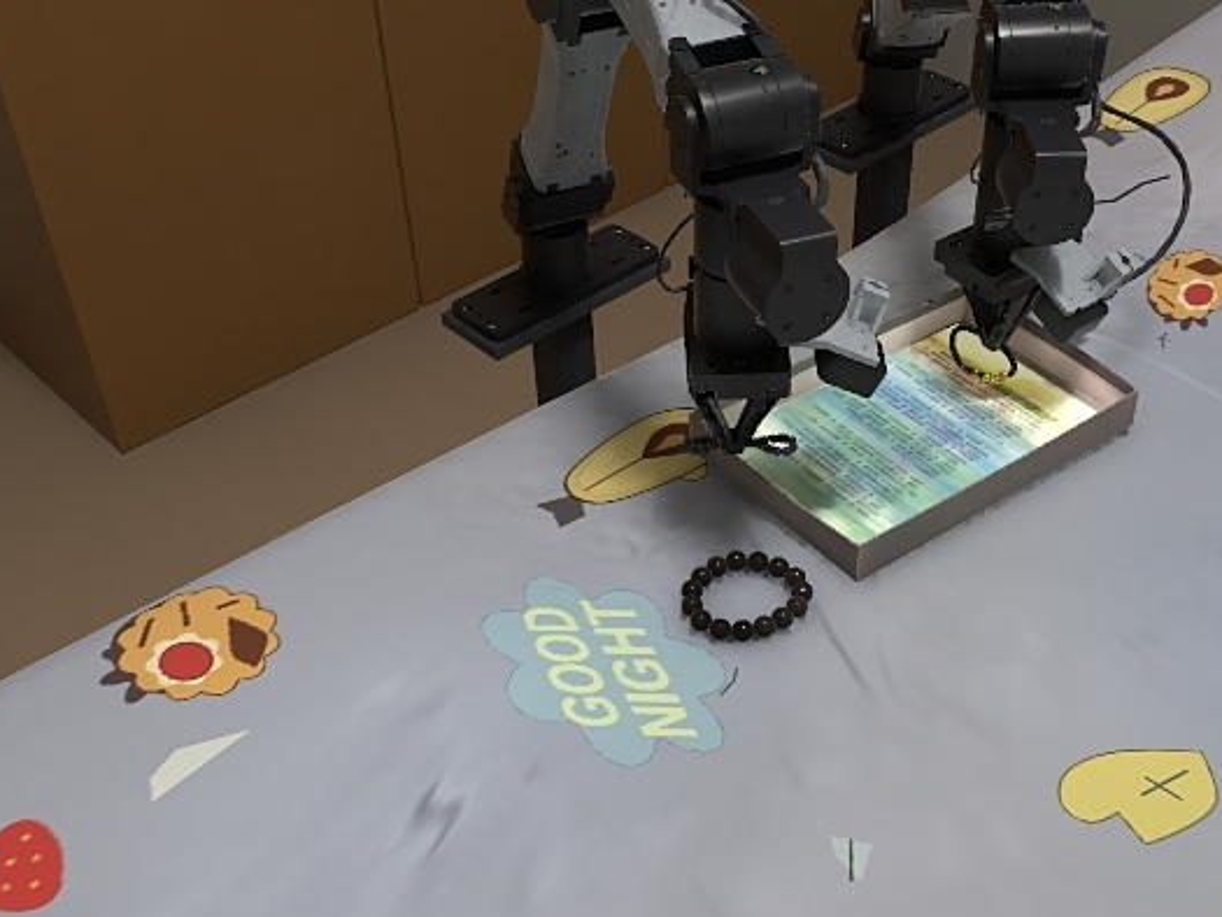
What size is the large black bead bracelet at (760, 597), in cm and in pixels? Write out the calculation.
Actual size ~ 8.8 cm
Endpoints: (679, 589), (807, 602)
Size in pixels = sqrt((807 - 679)**2 + (602 - 589)**2) = 129 px
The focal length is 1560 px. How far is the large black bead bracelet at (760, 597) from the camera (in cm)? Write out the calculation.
Distance = focal length * actual size / size in pixels = 1560 * 8.8 / 129 = 106.4 cm
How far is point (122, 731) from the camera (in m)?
0.994
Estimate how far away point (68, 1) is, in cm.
173.6
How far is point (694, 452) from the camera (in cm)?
109.5
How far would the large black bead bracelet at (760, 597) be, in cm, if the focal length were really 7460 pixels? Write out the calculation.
Distance = focal length * actual size / size in pixels = 7460 * 8.8 / 129 = 508.9 cm
